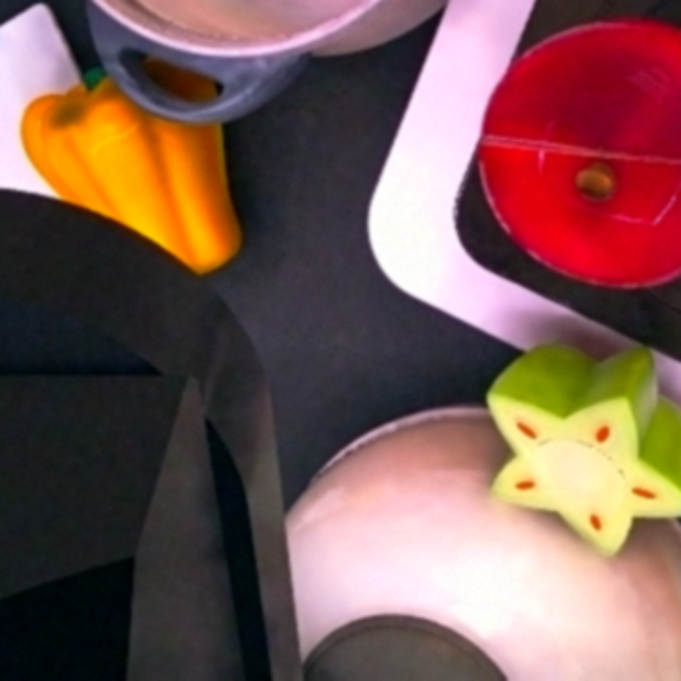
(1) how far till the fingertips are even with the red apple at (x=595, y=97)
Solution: 110 millimetres
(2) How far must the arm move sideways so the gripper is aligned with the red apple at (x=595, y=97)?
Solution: Right by 26 millimetres
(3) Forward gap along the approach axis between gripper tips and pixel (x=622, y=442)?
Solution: 94 millimetres
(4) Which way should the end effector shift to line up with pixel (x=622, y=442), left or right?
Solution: Right
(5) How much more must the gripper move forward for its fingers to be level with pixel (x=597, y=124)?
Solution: 107 millimetres
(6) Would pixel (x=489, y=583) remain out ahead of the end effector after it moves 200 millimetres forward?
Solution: No
